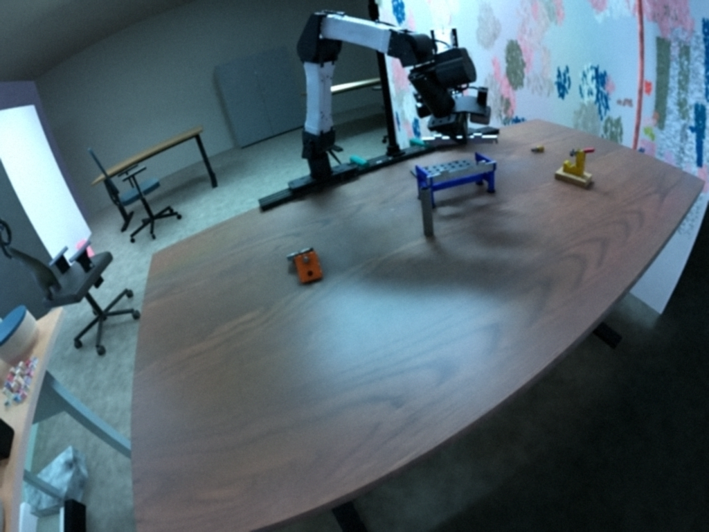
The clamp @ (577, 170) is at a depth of 67.9 cm.
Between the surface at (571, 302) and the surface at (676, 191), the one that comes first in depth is the surface at (571, 302).
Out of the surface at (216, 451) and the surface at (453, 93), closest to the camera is the surface at (216, 451).
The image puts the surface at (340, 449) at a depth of 32.8 cm.
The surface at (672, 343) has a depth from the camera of 93.1 cm.
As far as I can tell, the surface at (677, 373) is 82.4 cm from the camera.
